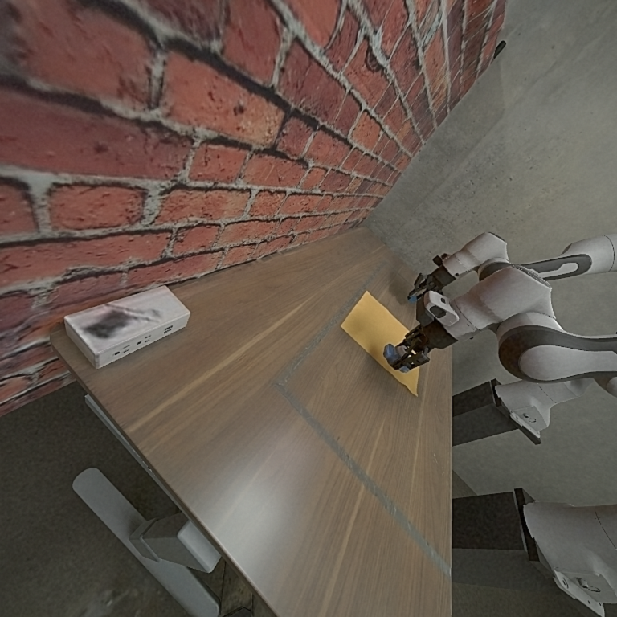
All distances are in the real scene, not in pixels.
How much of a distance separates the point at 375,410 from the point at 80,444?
108.1cm

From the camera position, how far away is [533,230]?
1.15 meters

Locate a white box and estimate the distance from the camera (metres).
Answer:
(118, 329), 0.336 metres

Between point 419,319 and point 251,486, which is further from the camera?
point 419,319

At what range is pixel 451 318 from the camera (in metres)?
0.50

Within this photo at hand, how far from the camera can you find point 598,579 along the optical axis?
0.51 meters

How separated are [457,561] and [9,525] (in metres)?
1.33

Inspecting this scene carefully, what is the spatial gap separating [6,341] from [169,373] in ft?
0.62

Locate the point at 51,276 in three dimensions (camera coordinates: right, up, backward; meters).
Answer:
(-0.312, 0.039, -0.289)

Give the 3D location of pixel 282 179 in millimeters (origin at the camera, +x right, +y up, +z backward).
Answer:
(-54, 267, -492)

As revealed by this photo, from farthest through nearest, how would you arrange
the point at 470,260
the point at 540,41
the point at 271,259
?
1. the point at 540,41
2. the point at 470,260
3. the point at 271,259

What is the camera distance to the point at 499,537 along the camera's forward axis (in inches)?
24.53

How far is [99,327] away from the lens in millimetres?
325

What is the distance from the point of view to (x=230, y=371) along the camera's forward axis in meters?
0.44

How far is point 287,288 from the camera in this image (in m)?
0.68

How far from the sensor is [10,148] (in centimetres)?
18.8

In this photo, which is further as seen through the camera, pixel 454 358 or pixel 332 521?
pixel 454 358

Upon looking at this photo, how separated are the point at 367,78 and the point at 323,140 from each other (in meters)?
0.13
